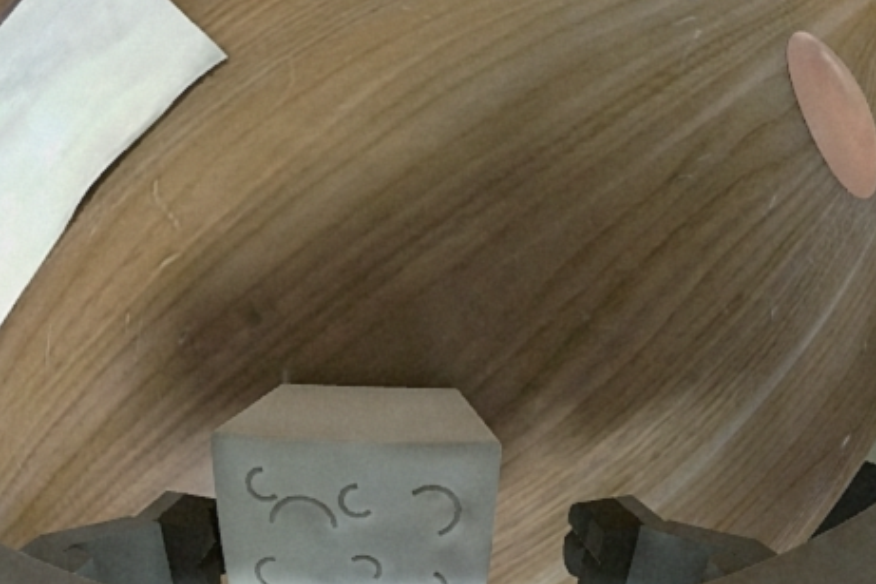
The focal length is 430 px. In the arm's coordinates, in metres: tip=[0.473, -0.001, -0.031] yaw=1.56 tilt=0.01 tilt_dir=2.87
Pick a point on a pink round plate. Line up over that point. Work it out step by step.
Pink round plate: pixel (816, 73)
Going straight down, the gripper lands at: (398, 473)
Offset right in the picture ≈ 0.208 m
Offset up in the picture ≈ 0.173 m
Picture right, in the arm's axes = (cos(yaw), sin(yaw)) = (cos(1.56), sin(1.56)) = (0.011, 1.000)
Picture up, in the arm's axes = (-sin(yaw), cos(yaw)) = (-1.000, 0.011)
Move = offset right × picture right + offset up × picture up = 0.208 × (0.011, 1.000) + 0.173 × (-1.000, 0.011) = (-0.171, 0.210) m
Goal = tip + move = (0.473, -0.001) + (-0.171, 0.210) = (0.302, 0.209) m
Distance to move = √((-0.171)² + 0.210²) = 0.271 m
Lined up before the move (within 0.02 m)? 0.271 ≥ 0.02, so no
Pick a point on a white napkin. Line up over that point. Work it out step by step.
White napkin: pixel (6, 116)
Going straight down, the gripper lands at: (398, 473)
Offset right in the picture ≈ -0.176 m
Offset up in the picture ≈ 0.134 m
Picture right, in the arm's axes = (cos(yaw), sin(yaw)) = (cos(1.56), sin(1.56)) = (0.011, 1.000)
Picture up, in the arm's axes = (-sin(yaw), cos(yaw)) = (-1.000, 0.011)
Move = offset right × picture right + offset up × picture up = -0.176 × (0.011, 1.000) + 0.134 × (-1.000, 0.011) = (-0.136, -0.175) m
Goal = tip + move = (0.473, -0.001) + (-0.136, -0.175) = (0.337, -0.176) m
Distance to move = √((-0.136)² + (-0.175)²) = 0.222 m
Lined up before the move (within 0.02 m)? 0.222 ≥ 0.02, so no
